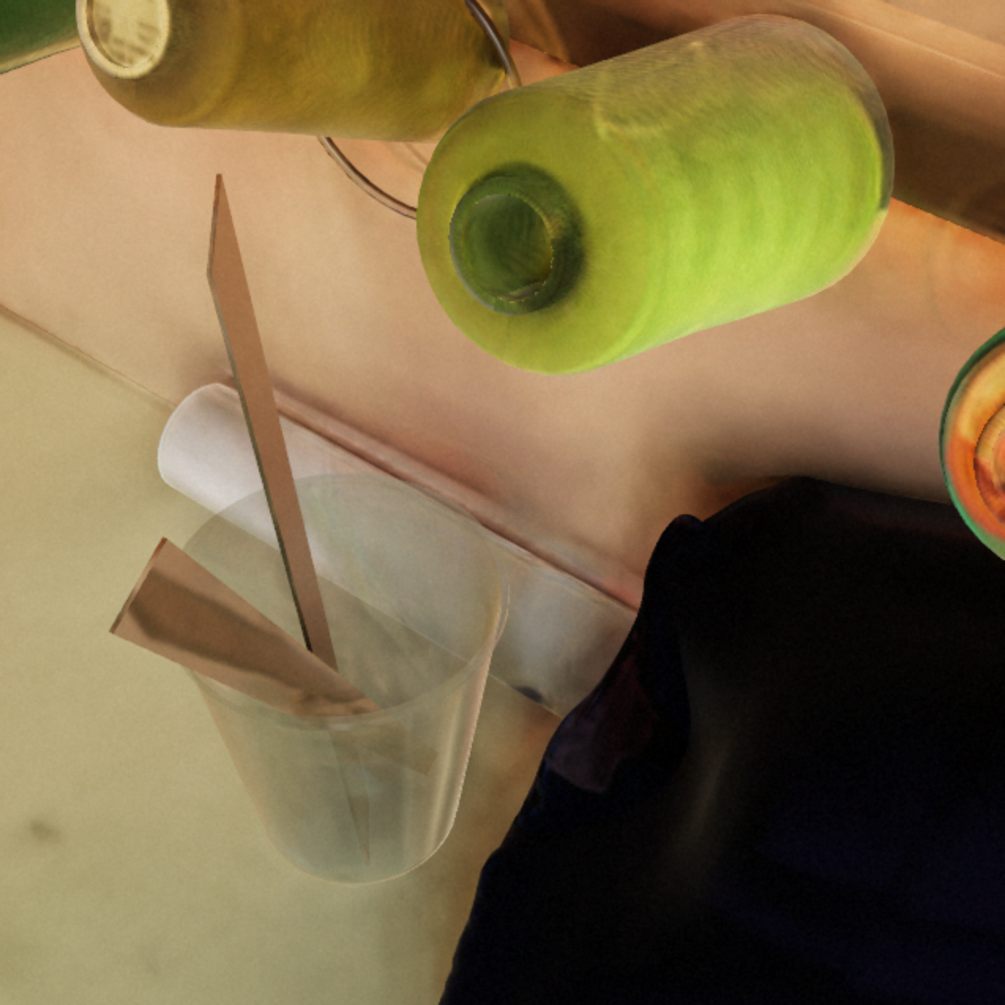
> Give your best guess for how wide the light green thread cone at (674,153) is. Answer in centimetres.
5.6 cm
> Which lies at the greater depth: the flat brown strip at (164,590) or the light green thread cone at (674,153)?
the flat brown strip
